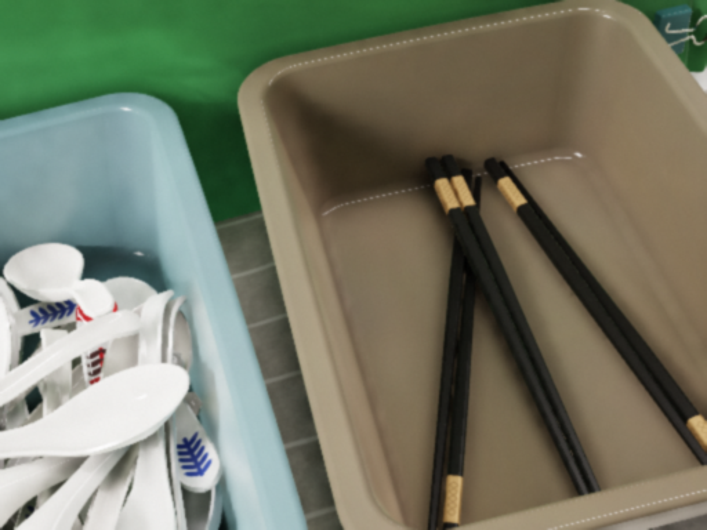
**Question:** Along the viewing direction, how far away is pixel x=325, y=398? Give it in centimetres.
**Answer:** 38.6

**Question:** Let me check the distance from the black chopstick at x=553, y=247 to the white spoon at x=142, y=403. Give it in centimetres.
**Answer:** 23.5

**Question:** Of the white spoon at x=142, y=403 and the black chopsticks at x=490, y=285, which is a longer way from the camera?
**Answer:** black chopsticks

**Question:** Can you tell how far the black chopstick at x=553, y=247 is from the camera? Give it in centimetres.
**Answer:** 53.1

